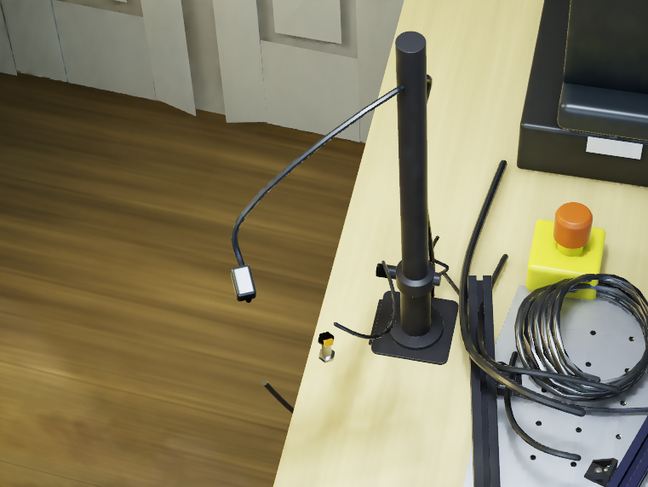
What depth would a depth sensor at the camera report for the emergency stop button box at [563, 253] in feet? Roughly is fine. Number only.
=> 6
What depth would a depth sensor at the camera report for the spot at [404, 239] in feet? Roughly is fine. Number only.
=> 6
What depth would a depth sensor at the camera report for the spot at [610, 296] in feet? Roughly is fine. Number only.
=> 6
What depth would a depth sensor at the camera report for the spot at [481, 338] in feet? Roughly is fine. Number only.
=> 6
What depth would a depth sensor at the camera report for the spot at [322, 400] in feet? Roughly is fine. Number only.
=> 6
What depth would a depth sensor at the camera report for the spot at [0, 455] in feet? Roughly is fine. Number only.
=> 9
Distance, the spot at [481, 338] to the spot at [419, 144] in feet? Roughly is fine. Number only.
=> 1
